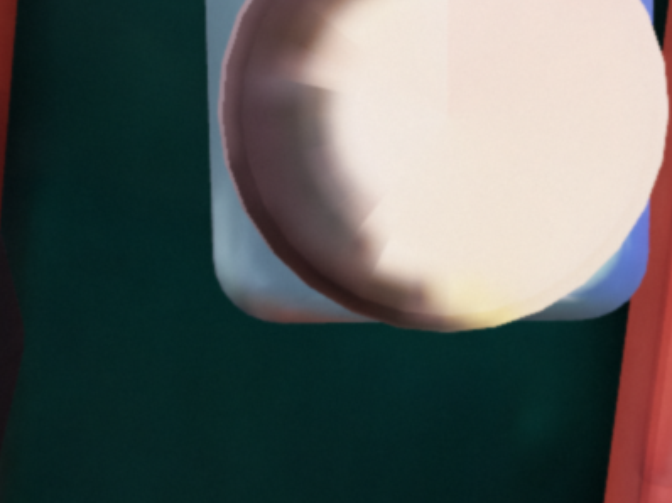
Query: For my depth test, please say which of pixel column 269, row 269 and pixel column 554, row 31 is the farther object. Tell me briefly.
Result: Pixel column 269, row 269, I'd say.
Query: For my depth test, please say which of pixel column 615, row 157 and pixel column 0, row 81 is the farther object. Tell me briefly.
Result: Pixel column 0, row 81, I'd say.
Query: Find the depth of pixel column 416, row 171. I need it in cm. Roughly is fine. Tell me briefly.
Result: That's 9 centimeters.
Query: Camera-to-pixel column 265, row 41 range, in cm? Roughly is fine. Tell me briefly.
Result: About 9 centimeters.
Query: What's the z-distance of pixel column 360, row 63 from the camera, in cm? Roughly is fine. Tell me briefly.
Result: Pixel column 360, row 63 sits about 9 centimeters away.
